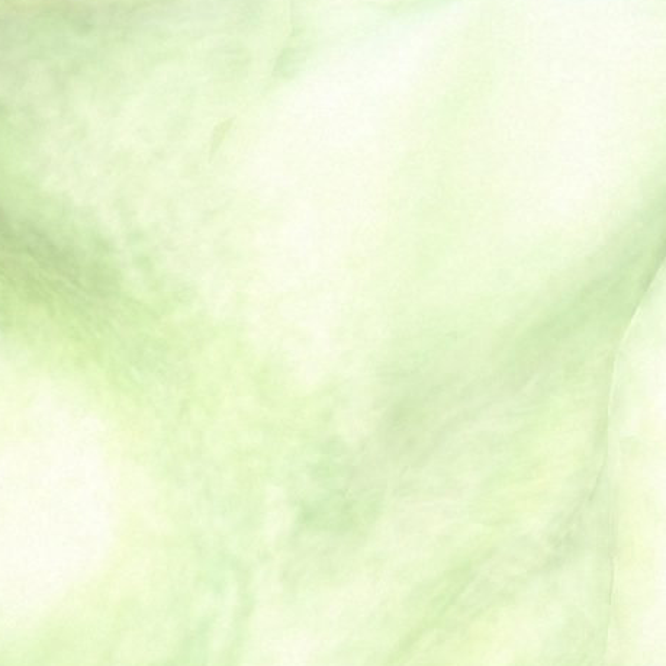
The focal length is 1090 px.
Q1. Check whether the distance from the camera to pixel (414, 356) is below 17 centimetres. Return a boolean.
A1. true

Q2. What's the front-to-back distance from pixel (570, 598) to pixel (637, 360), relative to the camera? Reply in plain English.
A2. Depth-wise, pixel (637, 360) exceeds pixel (570, 598) by 2.6 centimetres.

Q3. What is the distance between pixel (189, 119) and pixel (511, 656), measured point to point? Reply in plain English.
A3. The real-world distance between pixel (189, 119) and pixel (511, 656) is approximately 5.5 centimetres.

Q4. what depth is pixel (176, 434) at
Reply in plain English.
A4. The scene depth at pixel (176, 434) is 8.8 centimetres.

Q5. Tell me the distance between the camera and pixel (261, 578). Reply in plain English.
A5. Measured from the camera, pixel (261, 578) is 8.5 centimetres away.

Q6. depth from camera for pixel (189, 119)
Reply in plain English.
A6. The camera is separated from pixel (189, 119) by 7.5 centimetres.

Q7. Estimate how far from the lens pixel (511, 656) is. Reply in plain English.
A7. Relative to the camera, pixel (511, 656) sits at a depth of 9.7 centimetres.

